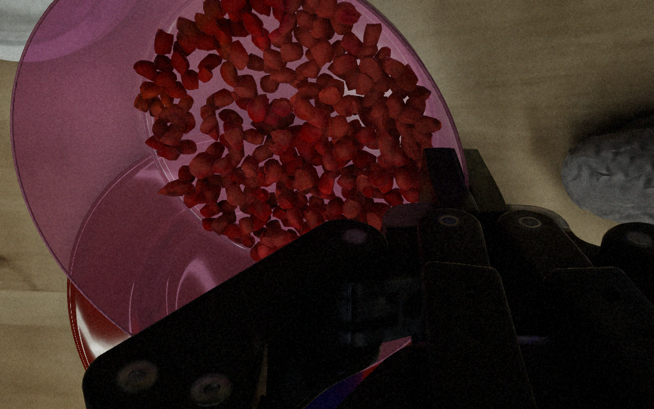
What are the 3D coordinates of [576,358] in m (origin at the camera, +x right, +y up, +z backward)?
(0.036, -0.022, -0.094)

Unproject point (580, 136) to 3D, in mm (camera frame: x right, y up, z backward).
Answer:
(106, 28, -276)

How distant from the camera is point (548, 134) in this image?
27.9 cm

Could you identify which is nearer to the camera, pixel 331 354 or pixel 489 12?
pixel 331 354

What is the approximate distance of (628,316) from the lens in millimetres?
91

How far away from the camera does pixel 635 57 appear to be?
258 mm

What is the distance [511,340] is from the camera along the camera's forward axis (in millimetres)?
86

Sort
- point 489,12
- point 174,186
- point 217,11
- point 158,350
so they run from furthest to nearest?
point 489,12 → point 174,186 → point 217,11 → point 158,350

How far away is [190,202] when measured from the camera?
217 mm

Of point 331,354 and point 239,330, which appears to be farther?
point 331,354

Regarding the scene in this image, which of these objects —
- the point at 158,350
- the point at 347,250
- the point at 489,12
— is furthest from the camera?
the point at 489,12

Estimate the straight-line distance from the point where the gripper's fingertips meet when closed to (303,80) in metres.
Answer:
0.052

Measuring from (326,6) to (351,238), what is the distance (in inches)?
3.18

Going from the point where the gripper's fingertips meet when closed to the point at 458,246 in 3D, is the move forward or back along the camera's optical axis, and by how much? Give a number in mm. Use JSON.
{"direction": "back", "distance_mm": 55}

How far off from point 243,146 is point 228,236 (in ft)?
0.111

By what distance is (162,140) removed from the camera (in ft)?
0.657

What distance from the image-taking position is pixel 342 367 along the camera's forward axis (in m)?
0.120

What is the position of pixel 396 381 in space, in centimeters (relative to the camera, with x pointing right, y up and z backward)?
(0.9, -2.4, -8.9)

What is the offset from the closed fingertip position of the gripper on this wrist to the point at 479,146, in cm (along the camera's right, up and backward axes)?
(3.6, 2.1, -12.0)

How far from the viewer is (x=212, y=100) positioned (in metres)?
0.199

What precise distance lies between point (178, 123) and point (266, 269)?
0.108 metres

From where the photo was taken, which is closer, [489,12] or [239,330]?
[239,330]

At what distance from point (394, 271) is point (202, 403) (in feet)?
0.159

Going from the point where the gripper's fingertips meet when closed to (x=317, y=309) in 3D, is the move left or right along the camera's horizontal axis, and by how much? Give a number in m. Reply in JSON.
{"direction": "left", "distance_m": 0.032}

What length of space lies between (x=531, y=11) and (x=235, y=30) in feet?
0.432

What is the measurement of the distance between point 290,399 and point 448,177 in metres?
0.063

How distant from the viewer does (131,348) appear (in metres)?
0.090
